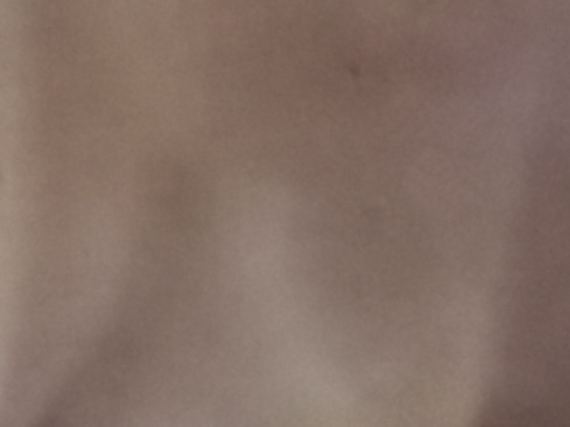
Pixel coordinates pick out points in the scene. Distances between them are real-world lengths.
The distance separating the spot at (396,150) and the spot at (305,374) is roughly 0.026 meters.
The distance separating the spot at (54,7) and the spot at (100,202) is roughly 0.021 meters.
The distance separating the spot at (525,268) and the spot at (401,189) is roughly 0.016 meters.
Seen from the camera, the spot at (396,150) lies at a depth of 0.095 meters.
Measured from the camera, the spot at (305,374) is 0.098 meters away.
